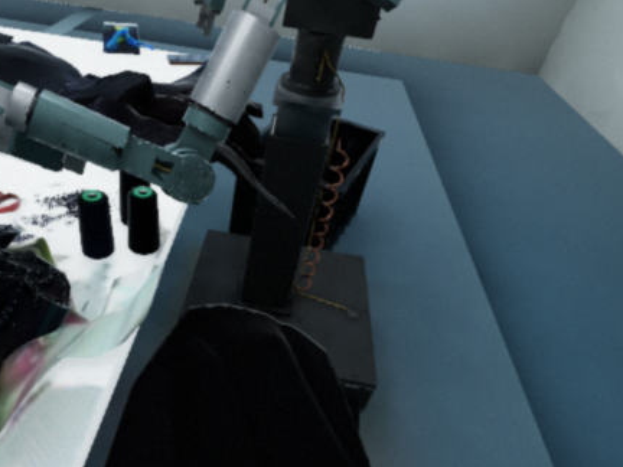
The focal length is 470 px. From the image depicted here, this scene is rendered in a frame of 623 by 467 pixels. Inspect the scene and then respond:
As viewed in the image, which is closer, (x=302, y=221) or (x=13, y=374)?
(x=13, y=374)

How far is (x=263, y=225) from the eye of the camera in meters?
1.225

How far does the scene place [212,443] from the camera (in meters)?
0.809

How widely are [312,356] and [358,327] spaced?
1.364 feet

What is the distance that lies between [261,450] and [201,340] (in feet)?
0.895

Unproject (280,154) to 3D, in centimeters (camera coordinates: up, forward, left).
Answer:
(18.0, 111.1, 7.7)

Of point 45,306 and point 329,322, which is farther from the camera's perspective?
point 329,322

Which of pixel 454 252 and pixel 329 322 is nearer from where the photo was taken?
pixel 329 322

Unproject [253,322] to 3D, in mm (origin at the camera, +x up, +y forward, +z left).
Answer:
(-203, 1063, 135)

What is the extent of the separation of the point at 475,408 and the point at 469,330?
0.366m

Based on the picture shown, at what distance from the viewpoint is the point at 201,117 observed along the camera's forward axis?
0.563m

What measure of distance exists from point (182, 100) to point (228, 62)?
61.8cm

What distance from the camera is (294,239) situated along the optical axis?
125.1 cm

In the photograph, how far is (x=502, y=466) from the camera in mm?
1483

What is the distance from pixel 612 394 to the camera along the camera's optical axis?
183.9 centimetres

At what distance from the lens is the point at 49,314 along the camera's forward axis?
55.3cm

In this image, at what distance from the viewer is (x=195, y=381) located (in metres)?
0.878
